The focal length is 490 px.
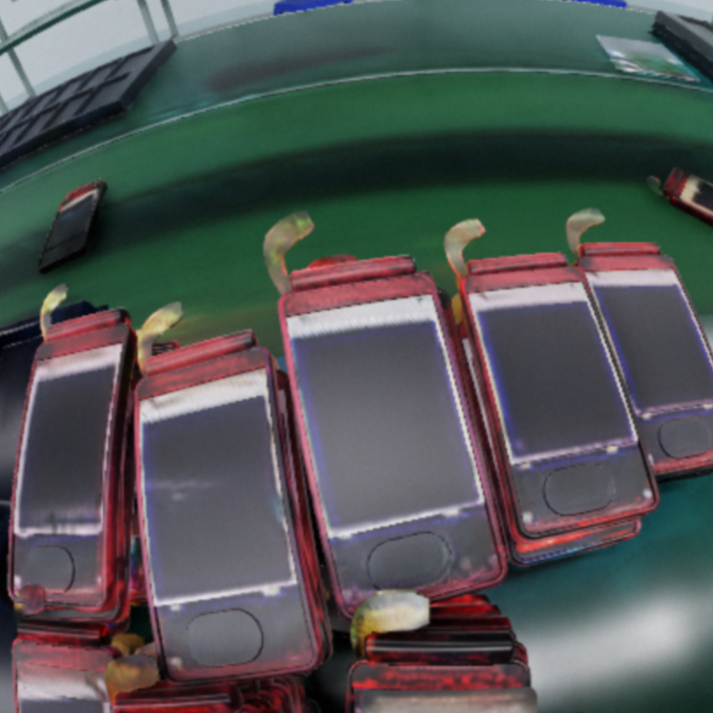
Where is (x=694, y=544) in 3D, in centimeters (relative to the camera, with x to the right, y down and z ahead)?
(15.6, 8.4, 17.3)

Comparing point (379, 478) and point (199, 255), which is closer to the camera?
point (379, 478)

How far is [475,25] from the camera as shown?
0.563 meters

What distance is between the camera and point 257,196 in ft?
1.203

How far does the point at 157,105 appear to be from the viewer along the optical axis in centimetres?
53.3

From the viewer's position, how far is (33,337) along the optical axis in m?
0.272

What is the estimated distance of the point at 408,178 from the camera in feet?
1.152

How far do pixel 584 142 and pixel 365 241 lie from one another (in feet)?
0.737

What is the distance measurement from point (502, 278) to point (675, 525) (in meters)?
0.141

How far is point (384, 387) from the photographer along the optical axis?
14.9 cm

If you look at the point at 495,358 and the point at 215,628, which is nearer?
the point at 215,628

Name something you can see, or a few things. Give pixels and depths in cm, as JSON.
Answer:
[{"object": "dark tray", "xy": [21, 126], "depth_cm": 63.4}]

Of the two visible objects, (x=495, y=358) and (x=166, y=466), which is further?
(x=495, y=358)

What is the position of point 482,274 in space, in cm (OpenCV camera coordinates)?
(5.0, -3.4, 18.9)

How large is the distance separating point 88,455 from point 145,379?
3.5 centimetres

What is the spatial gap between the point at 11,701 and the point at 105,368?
0.551ft

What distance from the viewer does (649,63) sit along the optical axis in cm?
46.8

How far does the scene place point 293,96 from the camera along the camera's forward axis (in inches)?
18.56
